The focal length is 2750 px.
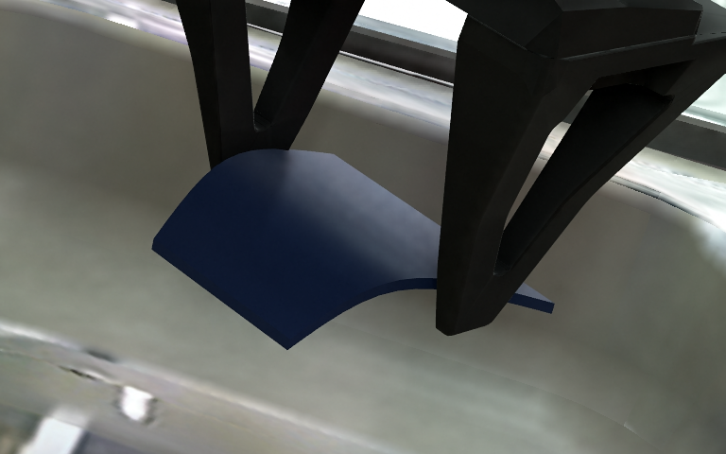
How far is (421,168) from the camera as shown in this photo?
73.2 cm

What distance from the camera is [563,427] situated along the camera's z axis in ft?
2.39

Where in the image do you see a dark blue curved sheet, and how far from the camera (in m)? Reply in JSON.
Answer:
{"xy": [326, 223], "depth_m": 0.543}

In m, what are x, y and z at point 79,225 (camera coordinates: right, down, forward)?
(-0.077, 0.000, 0.747)

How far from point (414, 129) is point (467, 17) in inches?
9.64

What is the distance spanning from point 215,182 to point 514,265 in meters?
0.06

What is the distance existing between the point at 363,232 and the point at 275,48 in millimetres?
212

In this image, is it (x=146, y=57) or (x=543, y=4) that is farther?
(x=146, y=57)

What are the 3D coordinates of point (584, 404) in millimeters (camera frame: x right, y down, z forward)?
(59, 47, 734)

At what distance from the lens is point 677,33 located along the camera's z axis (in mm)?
503

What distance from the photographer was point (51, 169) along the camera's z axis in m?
0.75

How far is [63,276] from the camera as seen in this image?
737 millimetres

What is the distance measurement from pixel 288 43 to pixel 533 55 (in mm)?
103

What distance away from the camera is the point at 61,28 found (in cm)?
73.9

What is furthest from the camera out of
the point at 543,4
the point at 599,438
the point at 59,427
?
the point at 599,438

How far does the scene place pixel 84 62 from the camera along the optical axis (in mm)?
741

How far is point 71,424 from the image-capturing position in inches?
26.35

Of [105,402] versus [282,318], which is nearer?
[282,318]
